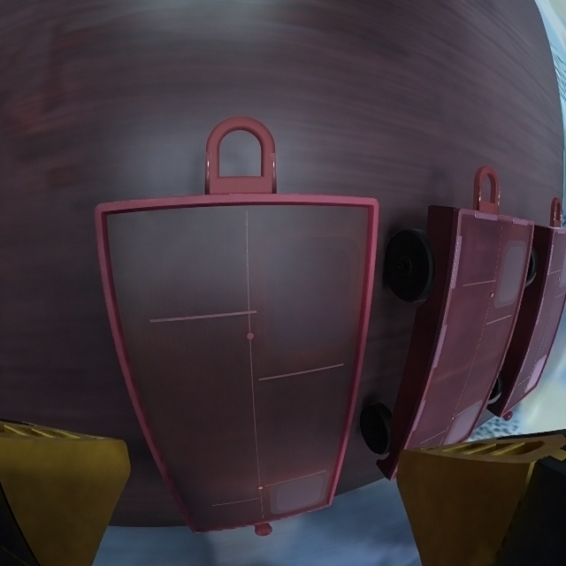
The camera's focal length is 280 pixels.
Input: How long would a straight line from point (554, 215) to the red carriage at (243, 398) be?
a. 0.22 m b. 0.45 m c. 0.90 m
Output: a. 0.22 m
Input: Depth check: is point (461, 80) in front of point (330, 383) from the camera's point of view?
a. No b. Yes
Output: a. No
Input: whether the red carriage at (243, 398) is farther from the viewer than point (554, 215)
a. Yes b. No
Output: b. No
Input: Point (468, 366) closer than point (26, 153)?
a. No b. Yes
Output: a. No
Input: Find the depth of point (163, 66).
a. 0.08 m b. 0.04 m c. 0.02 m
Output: a. 0.08 m
